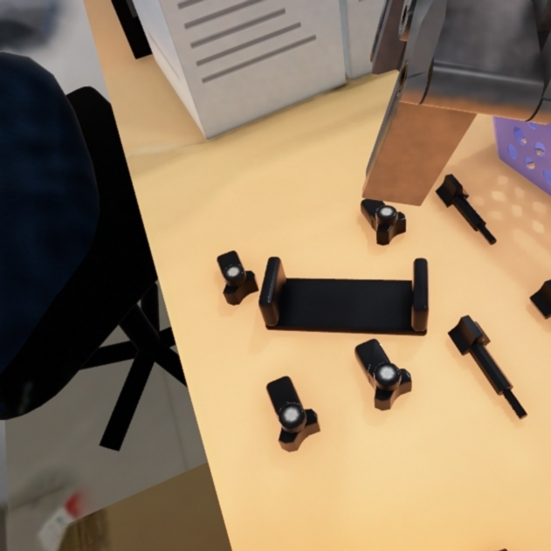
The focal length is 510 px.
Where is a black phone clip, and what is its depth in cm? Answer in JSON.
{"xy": [377, 313], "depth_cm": 23.9}
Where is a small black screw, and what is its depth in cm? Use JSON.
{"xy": [460, 334], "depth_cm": 22.3}
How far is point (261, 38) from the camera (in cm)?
32.0
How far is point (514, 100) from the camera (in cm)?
10.1
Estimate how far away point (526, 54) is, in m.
0.10
